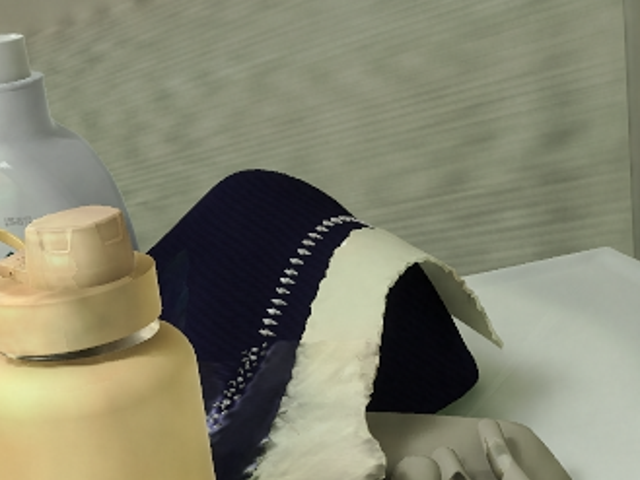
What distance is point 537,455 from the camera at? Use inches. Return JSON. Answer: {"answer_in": 30.2}
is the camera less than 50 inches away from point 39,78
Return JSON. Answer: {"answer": true}
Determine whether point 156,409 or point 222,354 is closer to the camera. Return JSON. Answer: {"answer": "point 156,409"}
